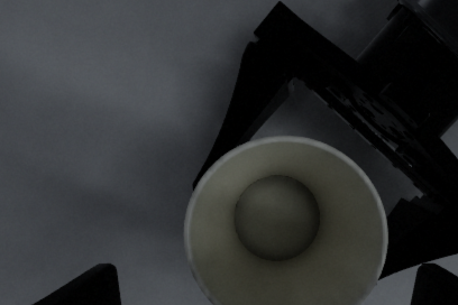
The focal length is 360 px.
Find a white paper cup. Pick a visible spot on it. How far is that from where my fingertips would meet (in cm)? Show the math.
Where the fingertips would meet: pixel (270, 284), depth ≈ 11.7 cm
White paper cup: pixel (285, 266), depth ≈ 20.4 cm
Ahead = object depth - fingertip depth = 20.4 - 11.7 = 8.7 cm
Right of the fingertips ≈ 0.6 cm
Down from the fingertips ≈ 1.0 cm
Distance = √(ahead² + right² + down²) = √(8.7² + 0.6² + 1.0²) = 8.8 cm
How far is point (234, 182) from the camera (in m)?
0.172
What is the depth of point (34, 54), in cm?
20.9
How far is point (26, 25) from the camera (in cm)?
20.8
